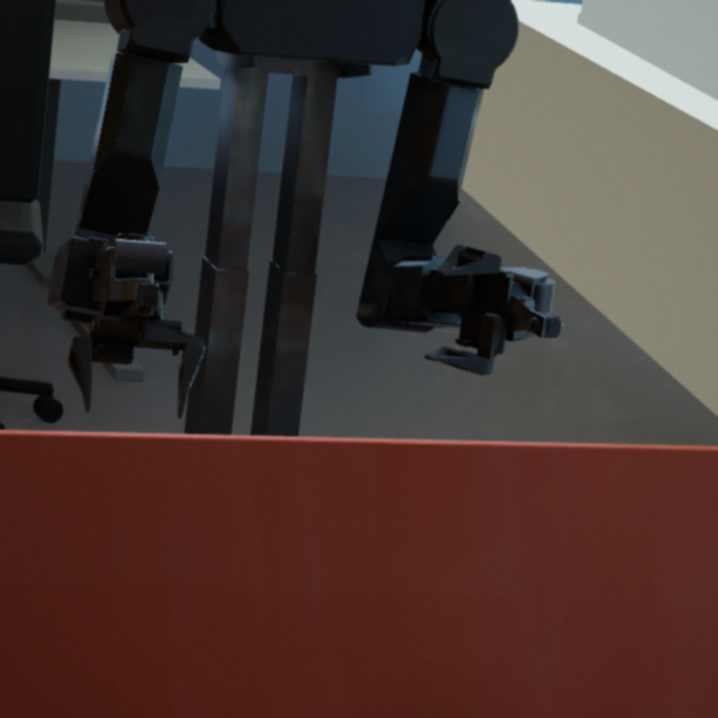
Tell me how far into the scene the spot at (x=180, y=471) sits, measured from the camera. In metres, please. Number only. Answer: 2.07
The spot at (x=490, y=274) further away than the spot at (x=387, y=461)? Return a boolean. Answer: true
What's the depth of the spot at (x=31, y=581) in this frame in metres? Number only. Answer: 2.06
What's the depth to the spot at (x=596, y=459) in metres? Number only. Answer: 2.17
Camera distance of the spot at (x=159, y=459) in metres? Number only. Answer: 2.06
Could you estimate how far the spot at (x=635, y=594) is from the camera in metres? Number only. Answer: 2.22
